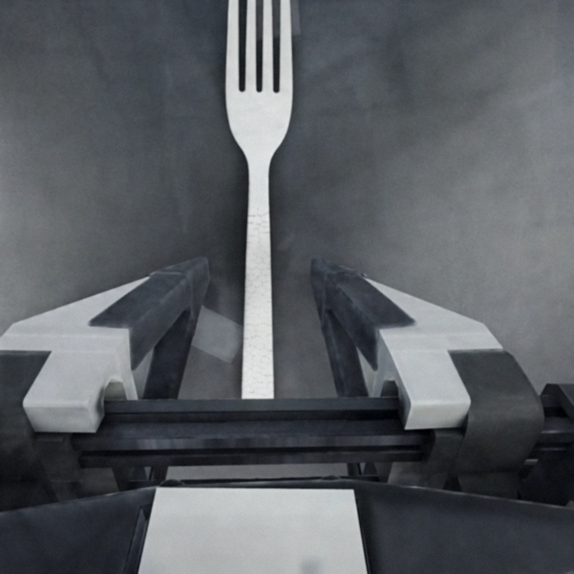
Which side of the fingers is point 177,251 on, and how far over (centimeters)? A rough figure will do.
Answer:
4 centimeters left.
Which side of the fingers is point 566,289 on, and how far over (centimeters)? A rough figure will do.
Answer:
14 centimeters right.
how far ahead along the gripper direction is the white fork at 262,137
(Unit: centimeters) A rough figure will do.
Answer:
It's 4 centimeters.
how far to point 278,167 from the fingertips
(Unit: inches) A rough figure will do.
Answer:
That's about 2 inches.
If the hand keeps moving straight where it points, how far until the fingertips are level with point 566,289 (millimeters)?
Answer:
It's 20 millimeters.
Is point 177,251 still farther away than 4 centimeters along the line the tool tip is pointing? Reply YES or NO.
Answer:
NO
